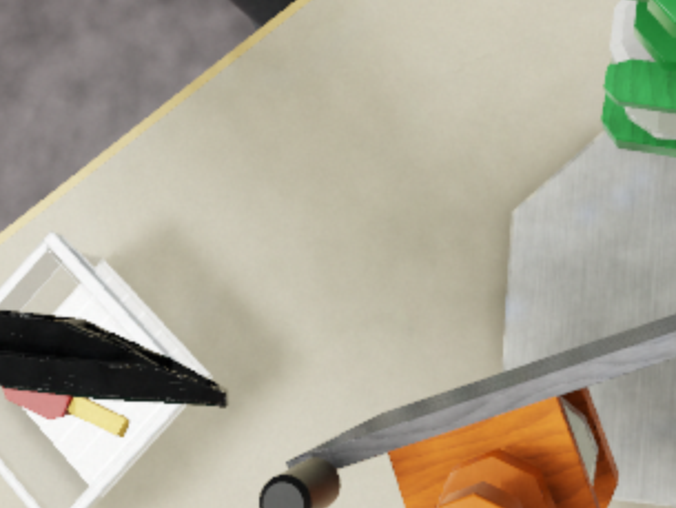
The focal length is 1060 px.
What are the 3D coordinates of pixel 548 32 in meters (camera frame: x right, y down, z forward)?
(0.091, -0.096, 0.450)

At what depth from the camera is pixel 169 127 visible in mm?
497

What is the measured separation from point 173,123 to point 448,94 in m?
0.131

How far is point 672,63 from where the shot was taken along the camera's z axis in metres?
0.249

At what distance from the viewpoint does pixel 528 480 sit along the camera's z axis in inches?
10.05

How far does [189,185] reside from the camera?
0.494m

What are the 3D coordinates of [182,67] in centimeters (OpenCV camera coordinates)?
(-19.8, -23.9, 135.3)

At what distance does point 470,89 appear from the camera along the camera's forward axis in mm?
458

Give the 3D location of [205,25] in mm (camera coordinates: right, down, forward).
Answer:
(-170, -292, 1347)

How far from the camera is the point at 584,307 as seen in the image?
42.6 centimetres

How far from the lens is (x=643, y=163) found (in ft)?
1.380

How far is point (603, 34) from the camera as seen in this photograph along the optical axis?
443mm

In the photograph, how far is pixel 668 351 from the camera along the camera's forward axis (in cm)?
26.0
